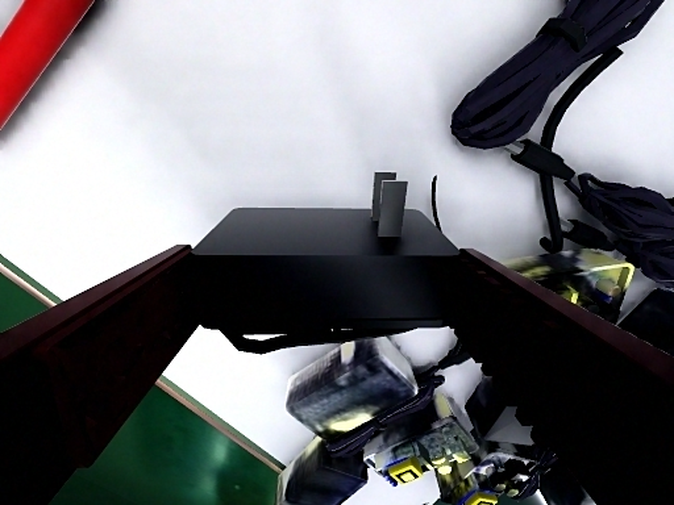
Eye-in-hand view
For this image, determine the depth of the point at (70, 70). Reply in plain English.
The depth at the point at (70, 70) is 105 millimetres.
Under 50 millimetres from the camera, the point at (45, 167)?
no
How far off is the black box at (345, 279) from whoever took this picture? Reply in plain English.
The camera's distance to the black box at (345, 279) comes out to 68 millimetres.
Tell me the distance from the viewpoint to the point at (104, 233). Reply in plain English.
The camera is separated from the point at (104, 233) by 134 millimetres.
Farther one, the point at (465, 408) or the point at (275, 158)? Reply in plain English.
Of the point at (465, 408) and the point at (275, 158), the one with the larger depth is the point at (465, 408).
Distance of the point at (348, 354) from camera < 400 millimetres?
yes
